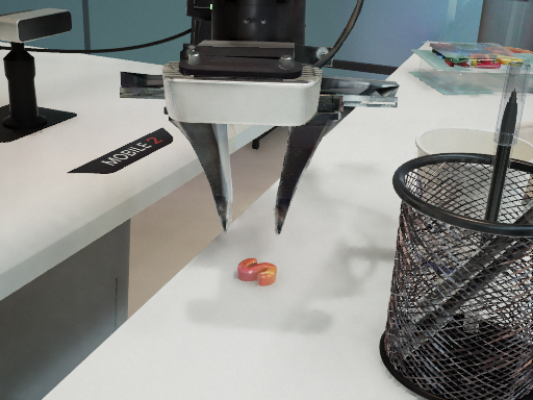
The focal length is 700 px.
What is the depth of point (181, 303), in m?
0.40
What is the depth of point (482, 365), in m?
0.35
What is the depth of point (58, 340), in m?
0.81
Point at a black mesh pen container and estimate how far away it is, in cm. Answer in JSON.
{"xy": [446, 370], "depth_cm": 31.8}
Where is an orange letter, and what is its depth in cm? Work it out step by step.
Location: (251, 266)
Edges: (237, 266), (276, 277)
Apparent span = √((276 - 237)² + (277 - 266)²) = 41 px
Physical span ≈ 2.5 cm
Depth = focal length · physical span / apparent span = 700 · 2.5 / 41 = 42.7 cm
